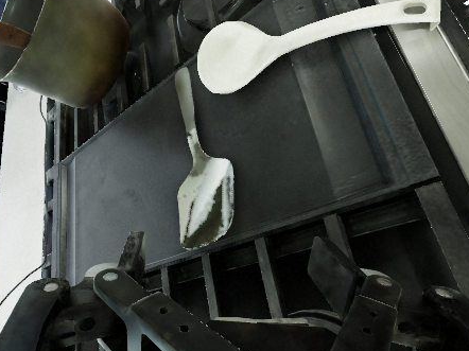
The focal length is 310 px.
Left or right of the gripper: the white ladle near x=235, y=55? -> right
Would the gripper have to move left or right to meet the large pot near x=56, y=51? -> left
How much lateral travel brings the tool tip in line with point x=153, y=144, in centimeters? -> 5.5 centimeters left
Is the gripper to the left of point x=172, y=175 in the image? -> no
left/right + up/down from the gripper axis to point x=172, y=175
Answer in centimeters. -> 3.1 centimeters left, 1.5 centimeters down
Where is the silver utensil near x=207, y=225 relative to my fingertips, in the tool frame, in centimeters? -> 0.2 centimeters right, 4.1 centimeters down, 11.1 centimeters forward
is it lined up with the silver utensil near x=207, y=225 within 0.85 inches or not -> no
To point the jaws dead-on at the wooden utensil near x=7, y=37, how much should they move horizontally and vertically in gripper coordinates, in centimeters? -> 21.1 centimeters left, 13.2 centimeters up
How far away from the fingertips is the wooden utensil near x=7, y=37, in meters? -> 0.351 meters
